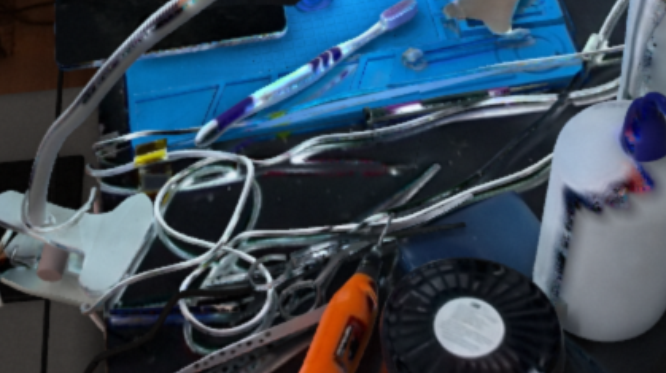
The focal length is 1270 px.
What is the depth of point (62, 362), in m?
1.346
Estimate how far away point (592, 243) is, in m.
0.630
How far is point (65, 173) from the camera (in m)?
1.509
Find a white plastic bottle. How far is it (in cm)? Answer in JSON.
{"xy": [620, 270], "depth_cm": 63.7}
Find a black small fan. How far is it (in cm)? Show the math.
Pixel: (487, 370)
Endpoints: (381, 345), (564, 345)
Size in the image = 564 − 381 = 183 px
Real size ≈ 9.4 cm
Depth = focal length × real size ÷ size in the image = 1270 × 9.4 ÷ 183 = 65.2 cm
